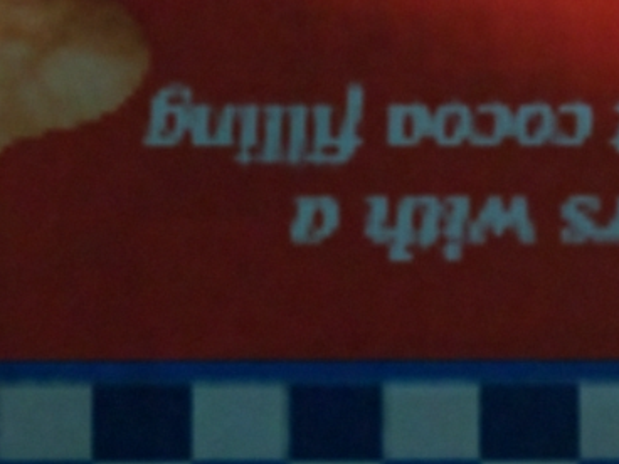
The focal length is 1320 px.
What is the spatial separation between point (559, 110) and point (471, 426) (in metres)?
0.02

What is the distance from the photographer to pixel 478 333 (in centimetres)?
6.7

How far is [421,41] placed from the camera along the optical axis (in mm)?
67

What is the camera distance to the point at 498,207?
0.221 feet

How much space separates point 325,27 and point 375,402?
0.02 metres

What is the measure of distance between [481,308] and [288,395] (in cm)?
1.1

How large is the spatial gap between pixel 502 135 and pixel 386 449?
0.66 inches

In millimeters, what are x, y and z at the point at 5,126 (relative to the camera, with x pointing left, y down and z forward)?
(15, -5, 66)

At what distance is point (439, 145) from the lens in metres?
0.07

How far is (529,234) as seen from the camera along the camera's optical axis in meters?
0.07

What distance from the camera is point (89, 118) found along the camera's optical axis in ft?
0.22

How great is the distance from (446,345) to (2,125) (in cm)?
2.5

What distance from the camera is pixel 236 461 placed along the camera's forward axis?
2.61 inches

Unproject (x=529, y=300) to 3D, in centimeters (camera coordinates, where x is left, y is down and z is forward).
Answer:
(-1.1, 0.3, 6.7)

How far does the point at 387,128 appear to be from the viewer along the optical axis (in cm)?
6.7

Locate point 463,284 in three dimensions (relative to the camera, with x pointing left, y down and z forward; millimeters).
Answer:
(-8, 3, 67)

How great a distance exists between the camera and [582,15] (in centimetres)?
6.8
